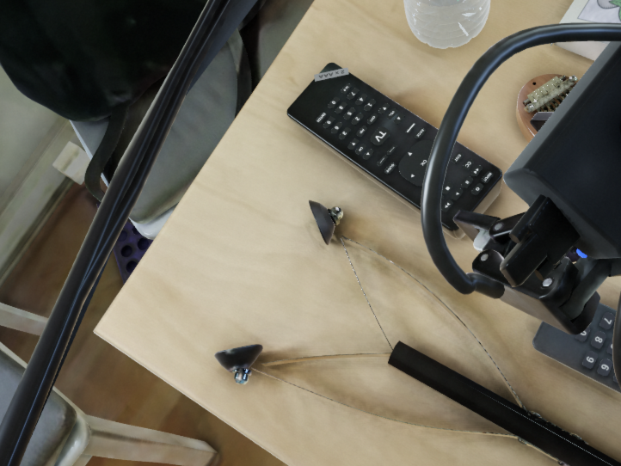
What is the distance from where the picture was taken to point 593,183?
19.2 cm

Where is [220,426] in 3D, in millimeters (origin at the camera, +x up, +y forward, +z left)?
(-341, 1226, 158)

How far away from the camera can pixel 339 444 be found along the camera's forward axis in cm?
45.8

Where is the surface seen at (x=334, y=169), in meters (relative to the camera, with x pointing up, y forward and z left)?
(0.048, 0.526, -0.018)

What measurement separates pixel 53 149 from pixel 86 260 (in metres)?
1.37

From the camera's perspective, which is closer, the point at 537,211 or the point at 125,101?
the point at 537,211

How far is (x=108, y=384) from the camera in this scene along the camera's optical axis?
129.7 cm

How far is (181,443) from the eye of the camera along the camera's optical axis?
108.8cm

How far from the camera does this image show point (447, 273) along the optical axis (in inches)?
7.06

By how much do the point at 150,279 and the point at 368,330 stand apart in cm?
17.1

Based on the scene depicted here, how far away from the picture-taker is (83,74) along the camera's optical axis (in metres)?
0.84

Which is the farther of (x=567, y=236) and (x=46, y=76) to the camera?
(x=46, y=76)

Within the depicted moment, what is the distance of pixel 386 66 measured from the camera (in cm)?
54.6

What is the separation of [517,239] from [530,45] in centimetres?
5.2

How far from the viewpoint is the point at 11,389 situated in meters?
0.81

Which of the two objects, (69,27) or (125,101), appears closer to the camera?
(69,27)

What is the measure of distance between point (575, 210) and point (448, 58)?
37.0cm
